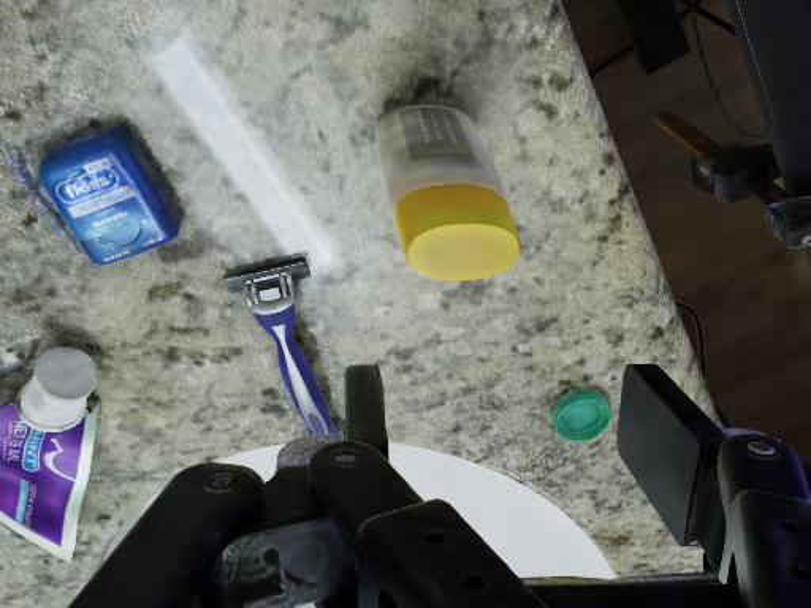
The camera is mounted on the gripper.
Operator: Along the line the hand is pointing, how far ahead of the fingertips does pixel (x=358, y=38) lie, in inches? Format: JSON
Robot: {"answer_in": 6.9}
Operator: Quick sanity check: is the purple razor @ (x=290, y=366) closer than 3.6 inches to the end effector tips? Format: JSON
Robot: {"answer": false}
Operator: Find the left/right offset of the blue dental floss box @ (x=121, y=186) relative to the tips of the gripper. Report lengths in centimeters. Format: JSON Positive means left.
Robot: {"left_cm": 12.3}
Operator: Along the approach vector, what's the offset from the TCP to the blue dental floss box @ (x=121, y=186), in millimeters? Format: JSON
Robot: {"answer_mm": 169}
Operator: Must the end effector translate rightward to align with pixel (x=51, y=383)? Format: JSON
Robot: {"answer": false}
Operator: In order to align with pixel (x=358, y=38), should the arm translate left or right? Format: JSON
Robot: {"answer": "left"}
